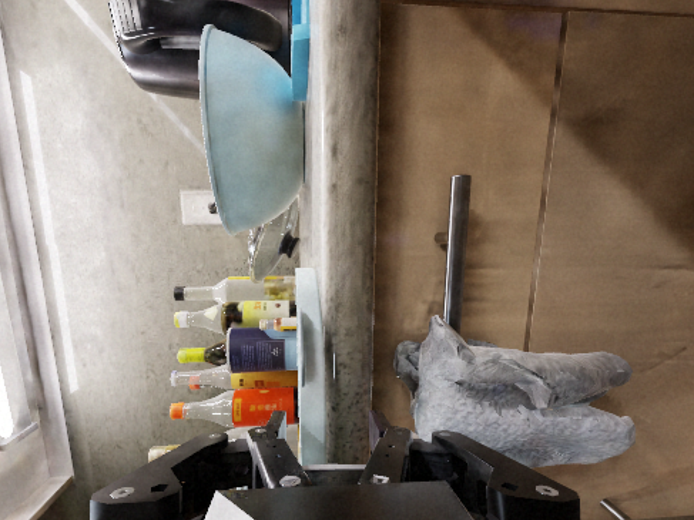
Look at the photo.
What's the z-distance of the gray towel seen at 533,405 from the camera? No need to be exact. 21 centimeters.
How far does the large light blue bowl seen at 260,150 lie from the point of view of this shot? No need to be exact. 35 centimeters.
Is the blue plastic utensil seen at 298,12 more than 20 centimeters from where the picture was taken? Yes.
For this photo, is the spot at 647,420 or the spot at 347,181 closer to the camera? The spot at 347,181.
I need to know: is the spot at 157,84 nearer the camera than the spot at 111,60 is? Yes.
